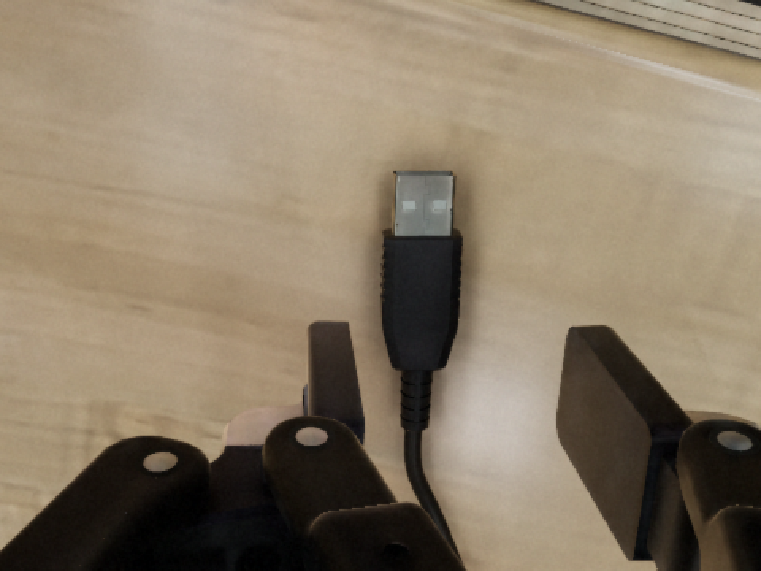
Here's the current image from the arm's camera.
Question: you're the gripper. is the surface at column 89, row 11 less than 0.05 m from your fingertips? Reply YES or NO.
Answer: NO

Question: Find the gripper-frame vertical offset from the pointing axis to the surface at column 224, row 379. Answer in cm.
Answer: 2.4 down

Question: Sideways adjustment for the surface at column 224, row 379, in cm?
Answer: 4.2 left

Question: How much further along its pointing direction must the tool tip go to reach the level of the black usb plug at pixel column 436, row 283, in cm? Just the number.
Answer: 3.3

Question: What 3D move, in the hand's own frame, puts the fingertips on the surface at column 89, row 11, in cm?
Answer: 6.6 left, then 5.5 up, then 4.4 forward

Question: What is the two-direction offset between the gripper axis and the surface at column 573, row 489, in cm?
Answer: 3.8 right, then 5.1 down

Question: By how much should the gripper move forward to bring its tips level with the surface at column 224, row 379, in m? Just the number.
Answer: 0.042

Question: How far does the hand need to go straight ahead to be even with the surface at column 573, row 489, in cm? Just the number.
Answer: 4.0

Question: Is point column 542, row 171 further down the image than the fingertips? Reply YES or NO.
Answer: NO

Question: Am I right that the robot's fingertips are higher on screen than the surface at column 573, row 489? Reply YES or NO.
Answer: YES

